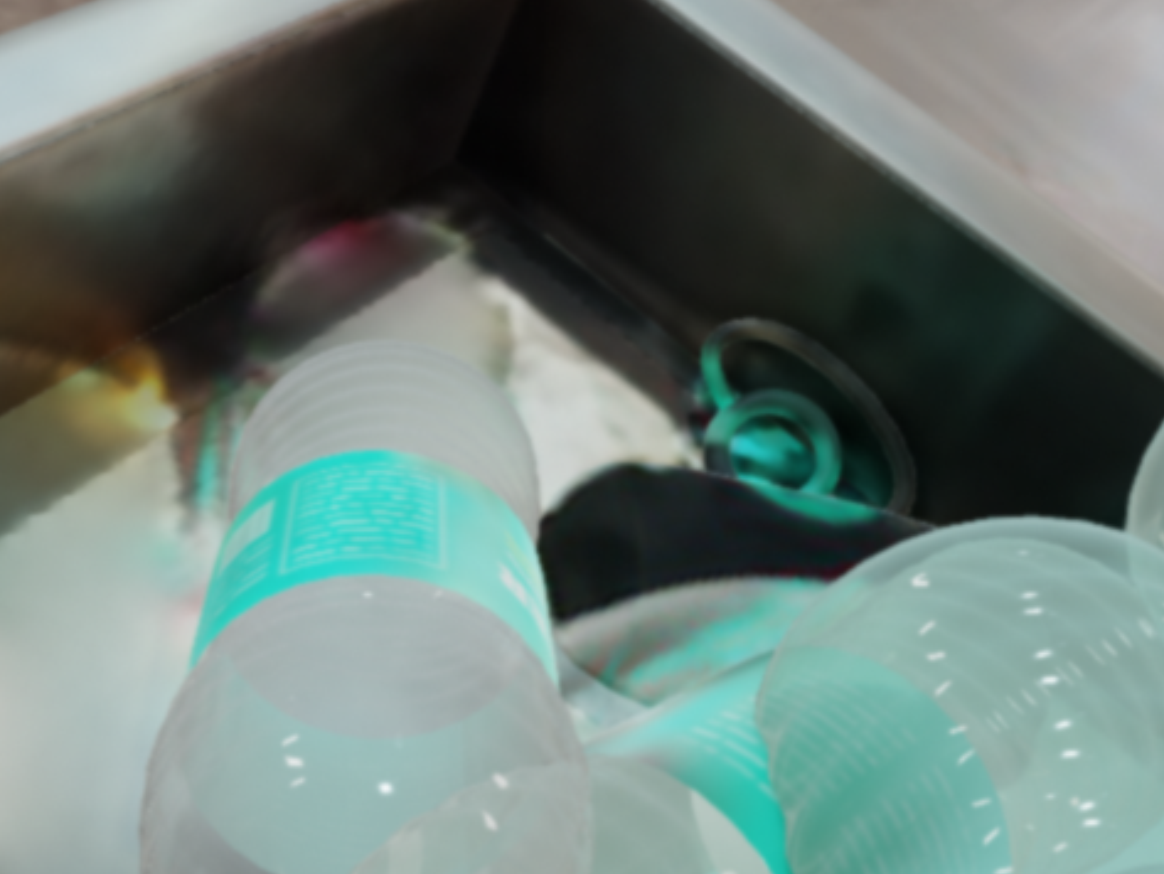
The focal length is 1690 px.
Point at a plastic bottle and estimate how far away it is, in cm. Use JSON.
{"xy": [355, 688], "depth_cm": 23.0}
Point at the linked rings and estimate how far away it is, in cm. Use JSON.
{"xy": [732, 417], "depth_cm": 44.6}
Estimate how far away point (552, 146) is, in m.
0.477
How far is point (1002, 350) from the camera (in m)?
0.421
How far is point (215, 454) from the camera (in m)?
0.403
